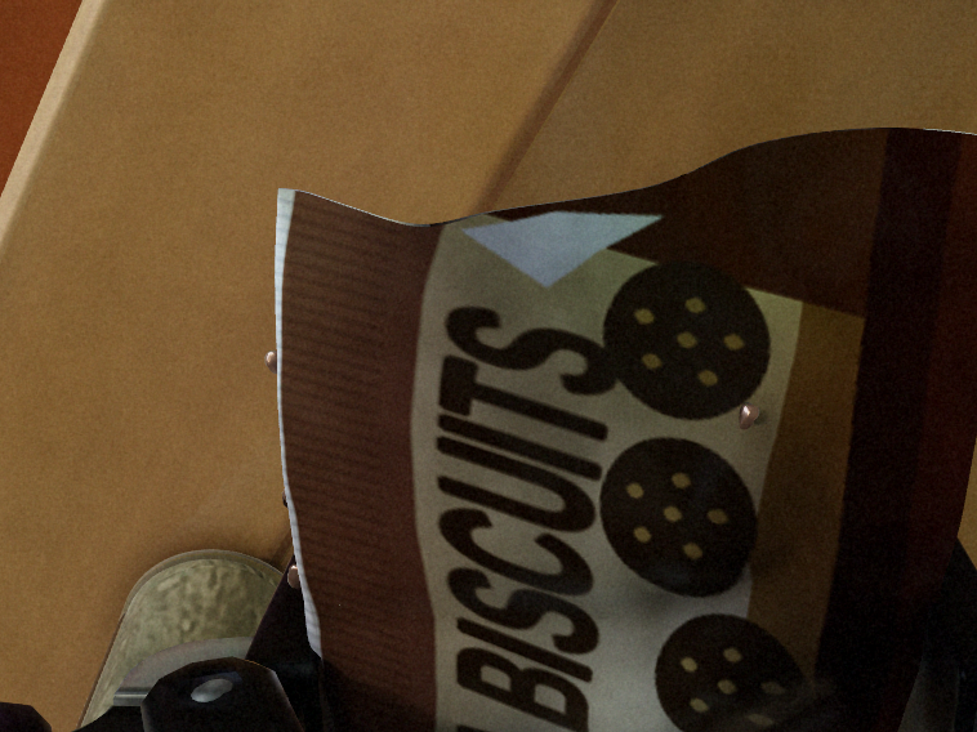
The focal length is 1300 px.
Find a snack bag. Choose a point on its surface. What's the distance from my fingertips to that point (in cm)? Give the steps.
Where the fingertips would meet: at (628, 568), depth ≈ 16.1 cm
Snack bag: at (723, 601), depth ≈ 12.0 cm
Ahead = object depth − fingertip depth = 12.0 − 16.1 = -4.1 cm
Right of the fingertips ≈ 0.8 cm
Down from the fingertips ≈ 0.1 cm
Total distance = √(ahead² + right² + down²) = √((-4.1)² + 0.8² + 0.1²) = 4.2 cm
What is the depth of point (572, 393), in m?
0.114
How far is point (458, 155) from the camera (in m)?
0.263
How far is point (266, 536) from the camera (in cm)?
30.2
